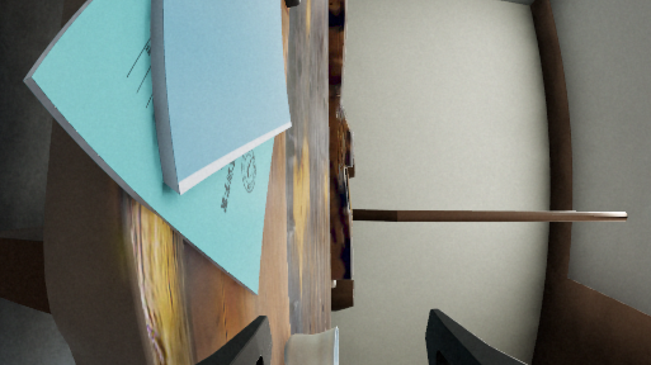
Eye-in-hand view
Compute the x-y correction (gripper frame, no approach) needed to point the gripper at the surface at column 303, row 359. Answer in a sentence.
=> In the tool frame, pointing the fingers straight at the surface at column 303, row 359 calls for a shift of 52 mm left and 289 mm down.
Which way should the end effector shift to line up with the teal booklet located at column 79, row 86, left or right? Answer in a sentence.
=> To center on the teal booklet located at column 79, row 86, the arm must translate left.
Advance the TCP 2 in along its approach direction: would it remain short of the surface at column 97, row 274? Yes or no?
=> no
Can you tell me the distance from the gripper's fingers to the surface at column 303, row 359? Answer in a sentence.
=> Distance from the claw tips to the surface at column 303, row 359 is estimated at 375 mm.
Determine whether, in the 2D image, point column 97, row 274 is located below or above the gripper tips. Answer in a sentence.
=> In the 2D image, point column 97, row 274 is above the gripper tips.
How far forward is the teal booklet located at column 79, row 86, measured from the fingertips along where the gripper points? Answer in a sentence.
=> Along the gripper's pointing direction, the teal booklet located at column 79, row 86 lies ahead of the fingertips by 15 mm.
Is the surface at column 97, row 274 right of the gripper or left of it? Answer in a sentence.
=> The side of the gripper that the surface at column 97, row 274 is on is the left.
